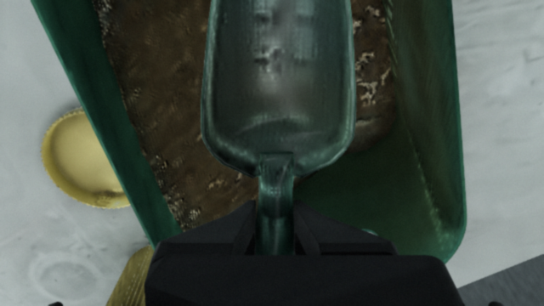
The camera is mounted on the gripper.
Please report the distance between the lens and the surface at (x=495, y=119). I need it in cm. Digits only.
41.3
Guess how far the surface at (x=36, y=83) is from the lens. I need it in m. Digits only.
0.400
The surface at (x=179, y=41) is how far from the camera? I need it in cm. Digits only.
29.4
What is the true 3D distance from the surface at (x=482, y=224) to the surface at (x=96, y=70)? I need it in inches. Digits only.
14.0
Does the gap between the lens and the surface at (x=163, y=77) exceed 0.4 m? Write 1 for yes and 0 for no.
0
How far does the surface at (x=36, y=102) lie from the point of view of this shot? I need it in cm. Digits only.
40.9
